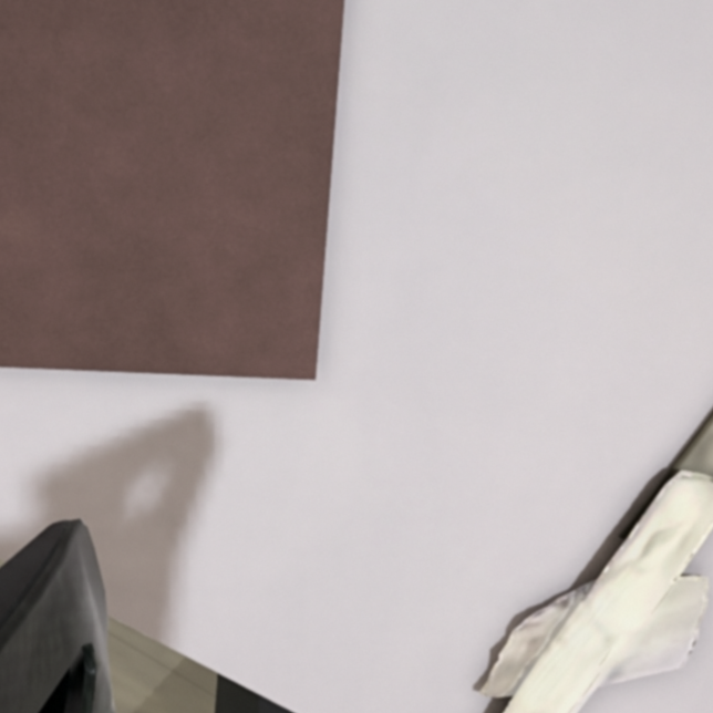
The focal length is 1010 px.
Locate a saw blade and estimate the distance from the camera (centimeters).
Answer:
(589,626), 28.7 centimeters

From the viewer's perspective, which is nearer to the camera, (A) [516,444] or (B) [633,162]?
(B) [633,162]

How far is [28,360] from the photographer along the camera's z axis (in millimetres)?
245

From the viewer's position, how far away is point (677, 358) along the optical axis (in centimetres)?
26.0

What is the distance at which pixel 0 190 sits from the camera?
0.225 m

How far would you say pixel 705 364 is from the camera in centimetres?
26.2

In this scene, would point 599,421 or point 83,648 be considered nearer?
point 83,648

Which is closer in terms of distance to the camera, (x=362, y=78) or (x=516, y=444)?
(x=362, y=78)

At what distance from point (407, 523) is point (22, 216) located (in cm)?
12.9

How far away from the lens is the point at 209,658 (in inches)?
11.70

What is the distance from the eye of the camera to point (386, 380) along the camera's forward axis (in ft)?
0.845

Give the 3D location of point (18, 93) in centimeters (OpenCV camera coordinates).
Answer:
(-7.3, -5.6, 21.6)

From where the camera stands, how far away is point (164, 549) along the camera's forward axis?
27.8cm

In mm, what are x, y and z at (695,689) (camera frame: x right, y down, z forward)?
(107, 105, 317)

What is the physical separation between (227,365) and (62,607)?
0.162m

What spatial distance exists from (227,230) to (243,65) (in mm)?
38

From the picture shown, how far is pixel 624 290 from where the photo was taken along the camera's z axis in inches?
9.85

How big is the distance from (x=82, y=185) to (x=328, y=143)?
56mm
